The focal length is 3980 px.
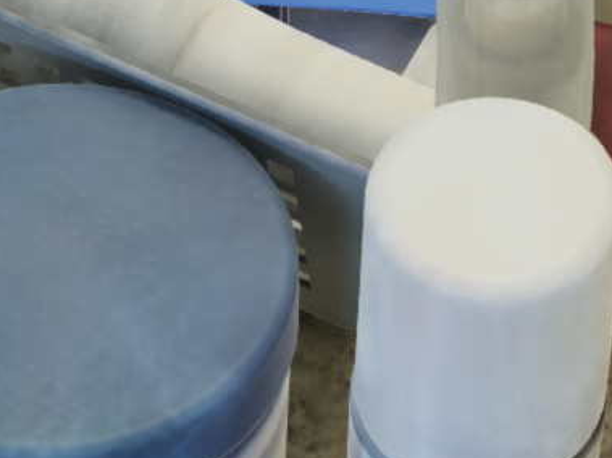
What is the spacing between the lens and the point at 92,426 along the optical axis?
1.841 feet

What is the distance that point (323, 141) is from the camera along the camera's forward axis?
58.8 cm

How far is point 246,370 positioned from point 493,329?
75mm

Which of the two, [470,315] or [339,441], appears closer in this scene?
[470,315]

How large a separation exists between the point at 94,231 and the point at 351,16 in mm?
113

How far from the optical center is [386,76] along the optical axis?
620 millimetres

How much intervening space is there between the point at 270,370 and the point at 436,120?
74 millimetres

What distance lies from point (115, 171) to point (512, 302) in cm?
10.9

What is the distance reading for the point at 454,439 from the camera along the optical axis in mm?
518

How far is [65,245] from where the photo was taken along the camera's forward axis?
0.581m

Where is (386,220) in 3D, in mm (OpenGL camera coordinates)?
(10, 1, -502)

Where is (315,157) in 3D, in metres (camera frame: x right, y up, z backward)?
(0.001, 0.011, -0.591)

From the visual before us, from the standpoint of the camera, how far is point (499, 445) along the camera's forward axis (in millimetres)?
519

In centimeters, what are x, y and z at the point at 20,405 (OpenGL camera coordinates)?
(-4.0, -2.5, -56.4)

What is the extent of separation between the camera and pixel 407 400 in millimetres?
517

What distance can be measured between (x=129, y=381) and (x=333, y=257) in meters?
0.062

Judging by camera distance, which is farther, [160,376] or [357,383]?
[160,376]

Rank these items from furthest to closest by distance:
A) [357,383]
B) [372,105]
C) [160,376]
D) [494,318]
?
1. [372,105]
2. [160,376]
3. [357,383]
4. [494,318]

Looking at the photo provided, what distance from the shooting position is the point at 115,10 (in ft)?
2.038

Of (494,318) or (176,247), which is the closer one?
(494,318)

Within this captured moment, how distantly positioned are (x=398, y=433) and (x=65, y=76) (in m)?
0.114

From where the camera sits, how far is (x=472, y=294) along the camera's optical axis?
1.628 ft

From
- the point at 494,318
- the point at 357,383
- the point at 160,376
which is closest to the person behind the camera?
the point at 494,318
